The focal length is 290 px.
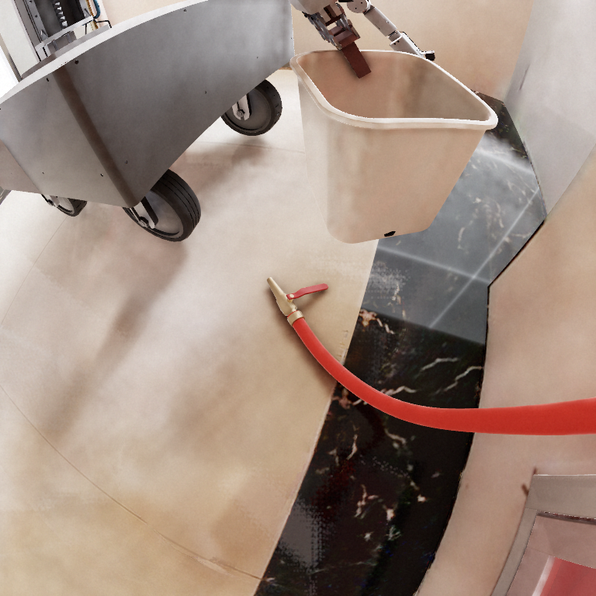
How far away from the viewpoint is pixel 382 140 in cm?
22.8

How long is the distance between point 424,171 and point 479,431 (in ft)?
0.844

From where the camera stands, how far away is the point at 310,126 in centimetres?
30.6

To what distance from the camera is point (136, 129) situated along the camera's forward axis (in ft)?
0.846

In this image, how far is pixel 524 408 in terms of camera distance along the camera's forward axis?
5.57 inches

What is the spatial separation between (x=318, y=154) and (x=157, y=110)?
20.4 cm

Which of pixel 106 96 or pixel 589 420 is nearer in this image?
pixel 589 420

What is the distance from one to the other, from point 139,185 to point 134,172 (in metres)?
0.018

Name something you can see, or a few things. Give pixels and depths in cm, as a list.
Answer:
- off-white rectangular bucket (407, 105): 36.0 cm
- brass nozzle (282, 300): 44.1 cm
- fire hose cabinet (559, 491): 12.9 cm
- red hose (547, 417): 11.6 cm

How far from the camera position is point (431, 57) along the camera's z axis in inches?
19.51

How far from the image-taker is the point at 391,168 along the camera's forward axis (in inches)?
10.35

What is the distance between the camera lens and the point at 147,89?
0.242 m

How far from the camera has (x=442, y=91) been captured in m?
0.283

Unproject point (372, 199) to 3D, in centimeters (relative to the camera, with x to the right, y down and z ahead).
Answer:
(8.2, -11.0, 30.5)

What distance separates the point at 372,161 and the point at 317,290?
0.786 ft

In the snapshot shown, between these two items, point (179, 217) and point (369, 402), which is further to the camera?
point (179, 217)

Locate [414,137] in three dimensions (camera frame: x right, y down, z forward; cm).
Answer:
(10.8, -14.8, 22.8)

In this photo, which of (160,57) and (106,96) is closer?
(106,96)
